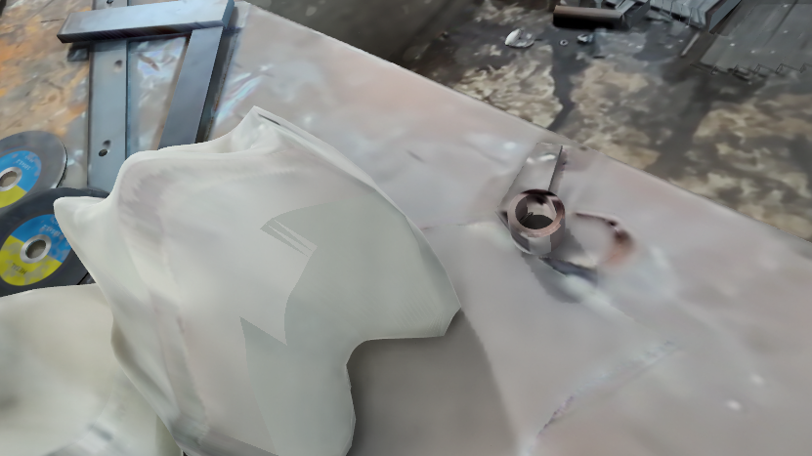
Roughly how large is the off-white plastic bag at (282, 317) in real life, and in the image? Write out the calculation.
Real size ≈ 18.1 cm
Opposite edges: (173, 146), (353, 428)
Size in pixels = √((353 - 173)² + (428 - 146)²) = 335 px
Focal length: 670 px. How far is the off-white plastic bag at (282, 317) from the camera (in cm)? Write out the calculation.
Depth = focal length × real size / size in pixels = 670 × 18.1 / 335 = 36.2 cm
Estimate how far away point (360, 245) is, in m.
0.36
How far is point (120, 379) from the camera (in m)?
0.39
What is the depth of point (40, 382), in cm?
37.1
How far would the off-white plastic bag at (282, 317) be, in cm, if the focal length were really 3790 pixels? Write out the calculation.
Depth = focal length × real size / size in pixels = 3790 × 18.1 / 335 = 204.8 cm
